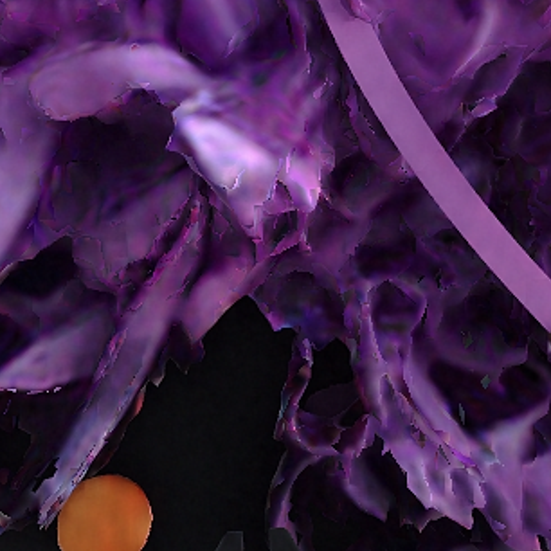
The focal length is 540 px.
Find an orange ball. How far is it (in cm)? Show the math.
Position in the image: (96, 528)
Endpoints: (57, 520), (150, 520)
Apparent size = 150 - 57 = 93 px
Actual size: about 2.1 cm
Depth = focal length * actual size / apparent size = 540 * 2.1 / 93 = 12.2 cm
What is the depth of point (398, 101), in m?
0.112
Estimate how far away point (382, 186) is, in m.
0.134
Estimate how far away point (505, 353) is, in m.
0.136
